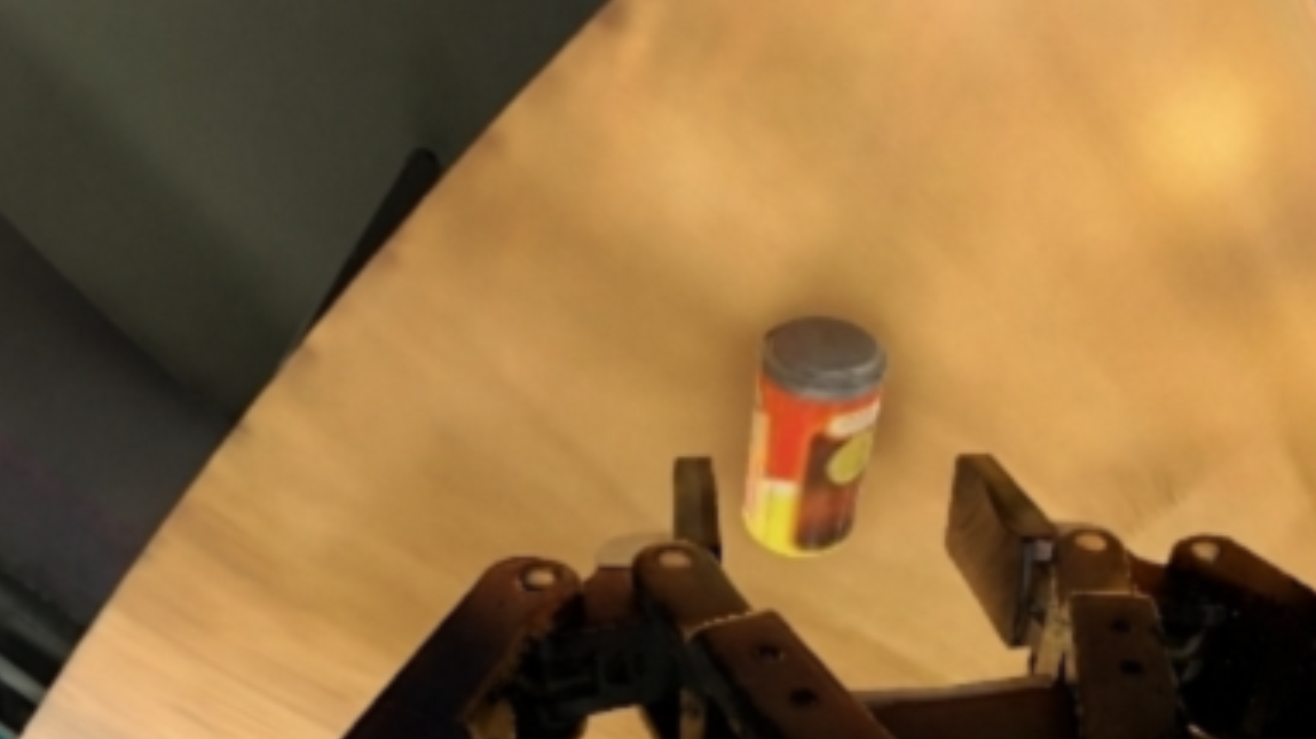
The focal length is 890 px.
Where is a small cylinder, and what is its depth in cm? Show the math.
Position in the image: (785, 479)
Edge pixels: (802, 556), (827, 316)
Apparent size = √((827 − 802)² + (556 − 316)²) = 241 px
Actual size ≈ 5.5 cm
Depth = focal length × actual size / apparent size = 890 × 5.5 / 241 = 20.3 cm
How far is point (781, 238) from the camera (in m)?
0.186
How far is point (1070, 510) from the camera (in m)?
0.233
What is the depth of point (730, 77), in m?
0.168
